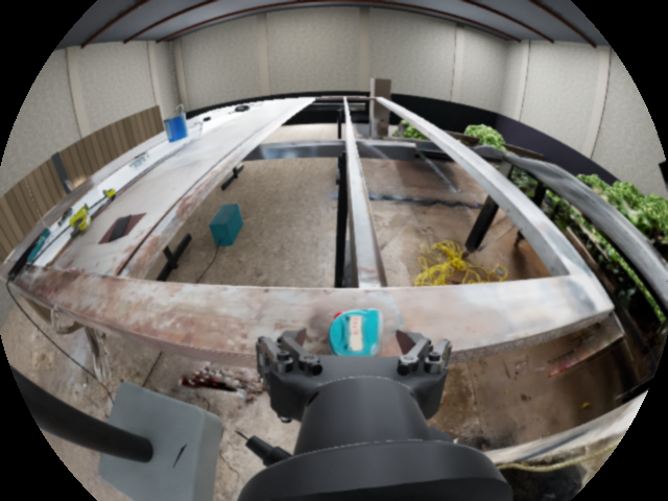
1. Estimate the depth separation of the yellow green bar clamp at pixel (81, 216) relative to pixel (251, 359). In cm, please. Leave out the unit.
23.2
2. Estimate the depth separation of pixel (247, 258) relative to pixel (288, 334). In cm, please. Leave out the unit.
160.5
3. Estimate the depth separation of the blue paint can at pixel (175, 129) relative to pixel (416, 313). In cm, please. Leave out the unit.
87.7
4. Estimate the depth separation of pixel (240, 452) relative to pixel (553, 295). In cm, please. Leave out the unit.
49.4
